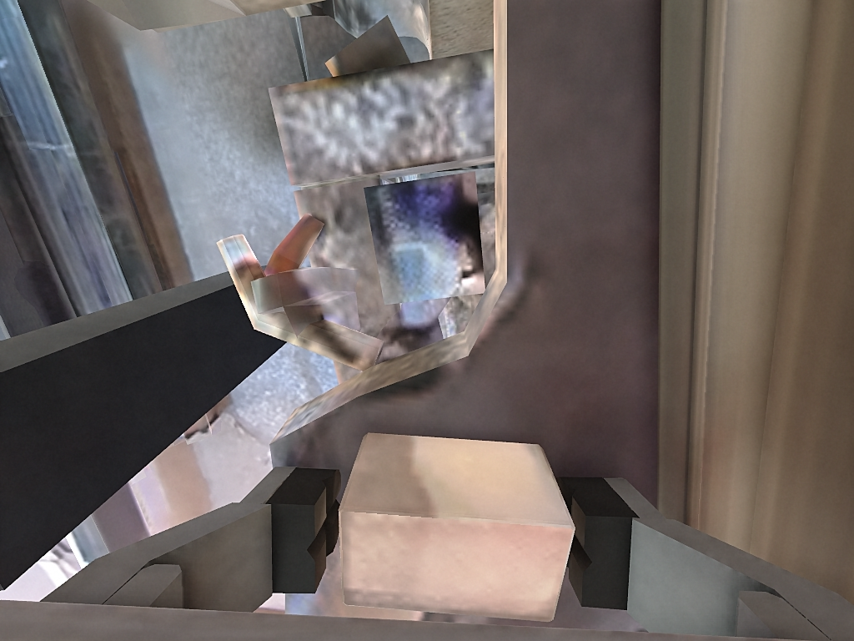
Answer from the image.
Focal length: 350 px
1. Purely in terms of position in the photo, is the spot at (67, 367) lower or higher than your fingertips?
Higher.
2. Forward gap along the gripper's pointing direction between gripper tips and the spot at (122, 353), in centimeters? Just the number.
25.1
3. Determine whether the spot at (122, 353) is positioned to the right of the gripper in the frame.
No.
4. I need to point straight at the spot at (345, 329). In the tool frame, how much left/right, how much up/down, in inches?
1.1 left, 1.5 up
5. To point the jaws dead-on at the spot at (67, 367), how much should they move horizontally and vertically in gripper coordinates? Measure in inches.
12.5 left, 0.4 down
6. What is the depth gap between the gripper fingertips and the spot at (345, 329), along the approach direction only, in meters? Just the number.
0.020
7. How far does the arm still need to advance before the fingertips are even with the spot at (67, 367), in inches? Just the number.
7.9
